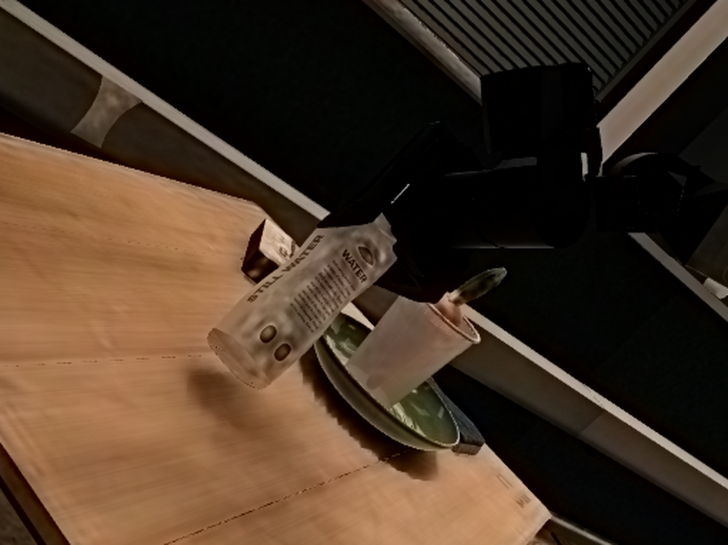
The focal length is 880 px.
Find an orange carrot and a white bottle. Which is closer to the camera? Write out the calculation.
Orange carrot: at (447, 301), depth ≈ 88.1 cm
White bottle: at (296, 313), depth ≈ 69.2 cm
Compare the depths: 69.2 < 88.1
Closer: white bottle
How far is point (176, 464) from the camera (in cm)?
59.7
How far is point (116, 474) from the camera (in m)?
0.541
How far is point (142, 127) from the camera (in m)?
1.409
